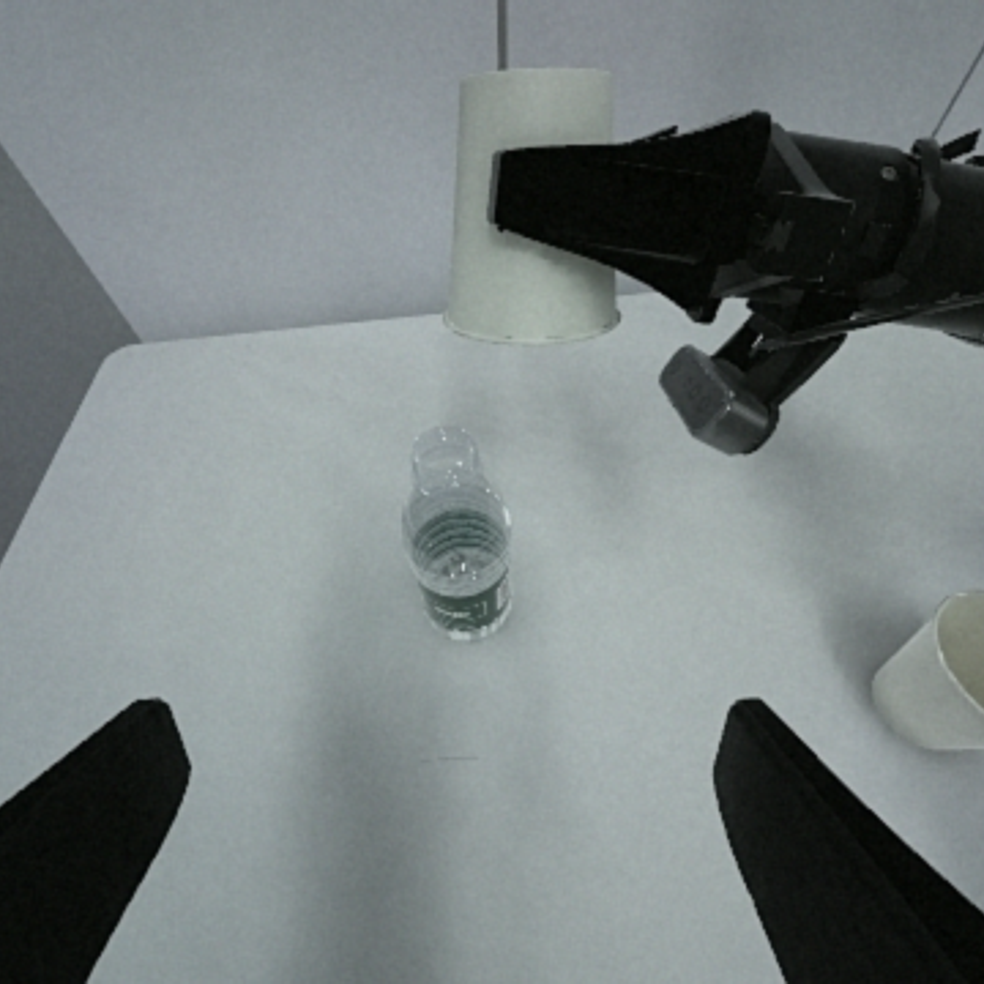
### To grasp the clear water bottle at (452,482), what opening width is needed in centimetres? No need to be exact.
6 cm.

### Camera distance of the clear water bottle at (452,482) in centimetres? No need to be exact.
22 cm.

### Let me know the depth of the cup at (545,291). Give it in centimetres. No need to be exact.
18 cm.

